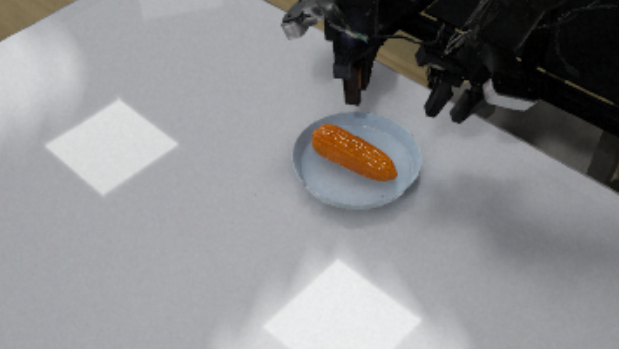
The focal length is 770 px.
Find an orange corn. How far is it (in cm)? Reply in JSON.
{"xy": [351, 157], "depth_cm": 104.0}
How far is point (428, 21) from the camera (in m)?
1.40
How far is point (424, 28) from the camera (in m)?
1.39
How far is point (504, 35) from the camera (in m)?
0.91
